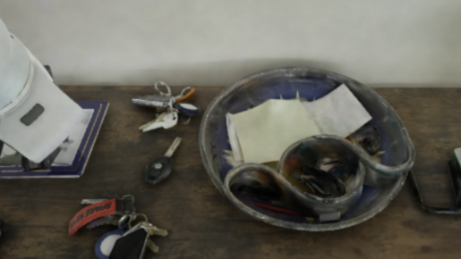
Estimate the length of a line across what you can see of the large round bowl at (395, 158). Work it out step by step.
Real size ≈ 27.3 cm
Opposite edges: (200, 124), (408, 172)
Apparent size = √((408 − 200)² + (172 − 124)²) = 213 px
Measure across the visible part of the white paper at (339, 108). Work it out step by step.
Real size ≈ 7.0 cm
Opposite edges: (316, 124), (356, 98)
Apparent size = √((356 − 316)² + (124 − 98)²) = 48 px
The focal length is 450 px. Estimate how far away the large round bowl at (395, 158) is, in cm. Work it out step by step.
Depth = focal length × real size / apparent size = 450 × 27.3 / 213 = 57.7 cm
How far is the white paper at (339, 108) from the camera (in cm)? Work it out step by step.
Depth = focal length × real size / apparent size = 450 × 7.0 / 48 = 65.6 cm
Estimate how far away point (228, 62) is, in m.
0.727
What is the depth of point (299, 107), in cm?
65.9
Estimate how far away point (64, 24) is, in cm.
67.9
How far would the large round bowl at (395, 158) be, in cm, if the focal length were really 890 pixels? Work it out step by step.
Depth = focal length × real size / apparent size = 890 × 27.3 / 213 = 114.1 cm
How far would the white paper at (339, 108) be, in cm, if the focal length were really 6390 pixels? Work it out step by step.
Depth = focal length × real size / apparent size = 6390 × 7.0 / 48 = 931.9 cm
